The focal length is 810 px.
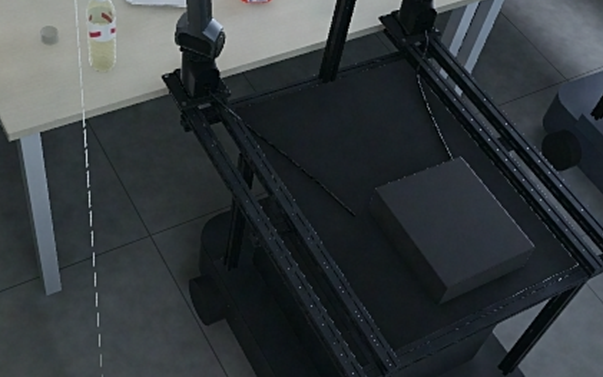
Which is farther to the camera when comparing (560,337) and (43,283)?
(560,337)

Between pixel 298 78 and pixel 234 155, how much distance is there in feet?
1.507

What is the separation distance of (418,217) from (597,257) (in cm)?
40.1

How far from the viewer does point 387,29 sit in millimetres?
2063

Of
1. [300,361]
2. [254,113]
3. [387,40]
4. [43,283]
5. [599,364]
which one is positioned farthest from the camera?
[387,40]

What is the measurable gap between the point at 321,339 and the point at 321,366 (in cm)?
48.9

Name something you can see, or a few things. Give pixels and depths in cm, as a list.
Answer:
- black box [444, 254]: 160.2 cm
- drink bottle [105, 62]: 182.1 cm

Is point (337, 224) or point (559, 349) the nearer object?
point (337, 224)

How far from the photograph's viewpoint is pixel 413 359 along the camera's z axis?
1535 millimetres

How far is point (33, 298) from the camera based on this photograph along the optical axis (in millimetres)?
2308

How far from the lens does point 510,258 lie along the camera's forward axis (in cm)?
162.2

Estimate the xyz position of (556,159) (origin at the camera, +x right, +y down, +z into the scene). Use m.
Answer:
(0.903, -0.102, 2.889)

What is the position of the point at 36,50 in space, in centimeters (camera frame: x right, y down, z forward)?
(-60.9, -31.6, 185.5)

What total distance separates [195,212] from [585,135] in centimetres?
134.1

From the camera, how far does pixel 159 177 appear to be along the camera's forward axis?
2.640m

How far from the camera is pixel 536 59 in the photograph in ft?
10.838

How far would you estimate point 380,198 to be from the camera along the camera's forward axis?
65.71 inches

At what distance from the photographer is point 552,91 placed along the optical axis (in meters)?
3.203
